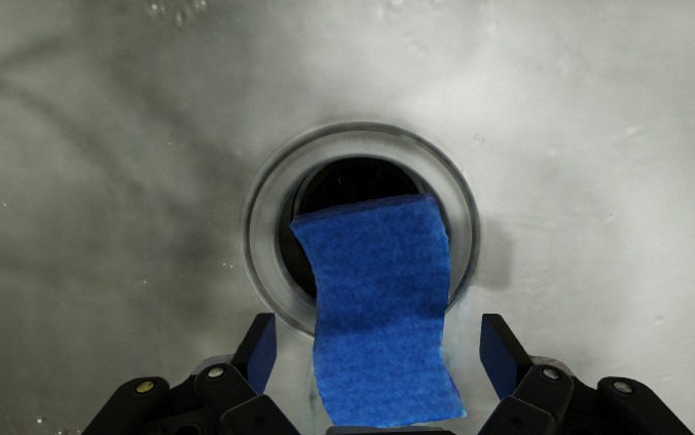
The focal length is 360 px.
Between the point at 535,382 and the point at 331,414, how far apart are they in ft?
0.382

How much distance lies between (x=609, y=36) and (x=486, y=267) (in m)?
0.115

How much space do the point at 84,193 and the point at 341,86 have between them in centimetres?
13.2

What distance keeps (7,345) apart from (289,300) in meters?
0.149

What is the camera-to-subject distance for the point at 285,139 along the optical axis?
17.0 cm

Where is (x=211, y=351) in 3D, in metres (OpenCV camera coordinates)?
(-0.073, 0.072, 0.202)

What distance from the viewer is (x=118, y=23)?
153 millimetres

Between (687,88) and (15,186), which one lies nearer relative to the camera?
(687,88)

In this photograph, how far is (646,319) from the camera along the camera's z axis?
0.185m

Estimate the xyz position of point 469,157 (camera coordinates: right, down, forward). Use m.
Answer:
(0.058, -0.028, 0.169)

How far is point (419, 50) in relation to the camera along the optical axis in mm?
153

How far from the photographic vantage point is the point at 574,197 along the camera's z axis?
170 millimetres

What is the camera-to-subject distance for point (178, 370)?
0.204 m

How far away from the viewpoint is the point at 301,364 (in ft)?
0.671

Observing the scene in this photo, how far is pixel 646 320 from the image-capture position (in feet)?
0.608

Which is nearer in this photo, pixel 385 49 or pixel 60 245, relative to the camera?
pixel 385 49

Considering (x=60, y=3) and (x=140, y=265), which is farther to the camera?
(x=140, y=265)
